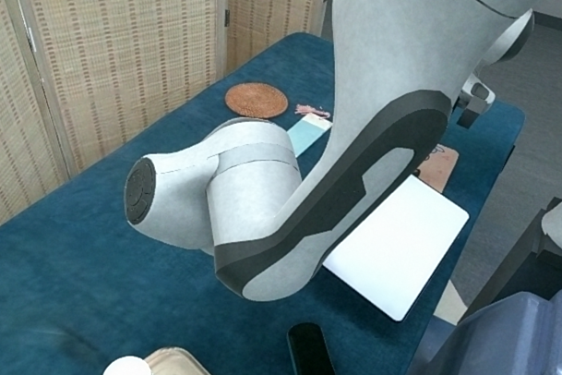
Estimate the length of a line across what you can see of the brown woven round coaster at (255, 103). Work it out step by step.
Real span ≈ 15.1 cm
Edge pixels: (225, 100), (286, 100)
Span in the image = 286 - 225 = 61 px
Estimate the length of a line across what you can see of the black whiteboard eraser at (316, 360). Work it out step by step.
Real span ≈ 5.3 cm
Edge pixels: (293, 366), (330, 358)
Span in the image = √((330 - 293)² + (366 - 358)²) = 38 px
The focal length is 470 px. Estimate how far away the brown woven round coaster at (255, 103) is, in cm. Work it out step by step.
Distance = focal length × real span / span in the image = 470 × 15.1 / 61 = 116.3 cm
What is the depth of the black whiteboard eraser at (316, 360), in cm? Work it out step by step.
Distance = focal length × real span / span in the image = 470 × 5.3 / 38 = 65.6 cm
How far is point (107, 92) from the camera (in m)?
1.149
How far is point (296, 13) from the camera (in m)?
1.439
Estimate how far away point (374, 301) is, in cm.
69.2
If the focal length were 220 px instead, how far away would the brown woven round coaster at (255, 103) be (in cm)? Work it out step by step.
Distance = focal length × real span / span in the image = 220 × 15.1 / 61 = 54.5 cm
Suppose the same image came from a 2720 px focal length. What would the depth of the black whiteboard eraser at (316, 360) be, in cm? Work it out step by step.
Distance = focal length × real span / span in the image = 2720 × 5.3 / 38 = 379.4 cm
